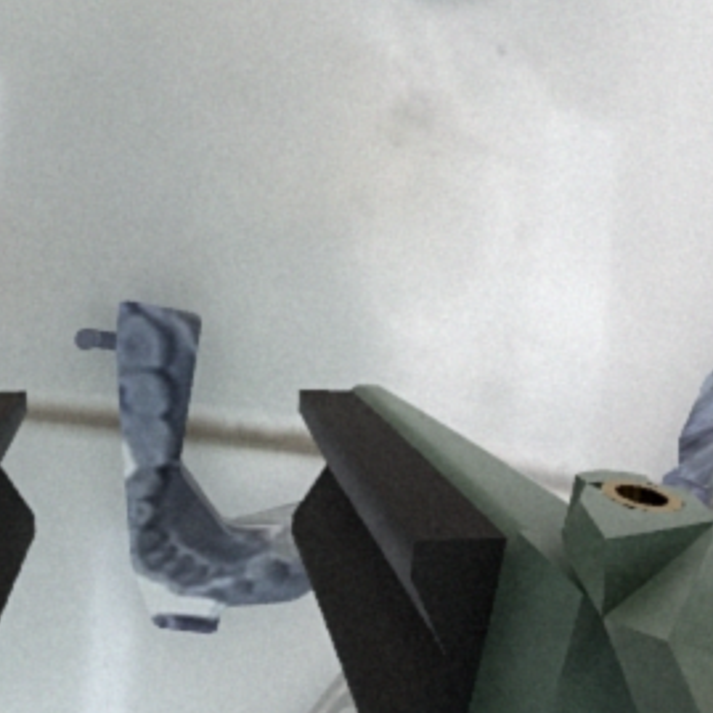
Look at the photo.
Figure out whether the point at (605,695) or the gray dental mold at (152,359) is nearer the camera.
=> point at (605,695)
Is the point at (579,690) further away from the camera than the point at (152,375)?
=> no
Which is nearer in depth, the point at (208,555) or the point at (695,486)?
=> point at (208,555)
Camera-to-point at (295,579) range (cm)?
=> 15.1
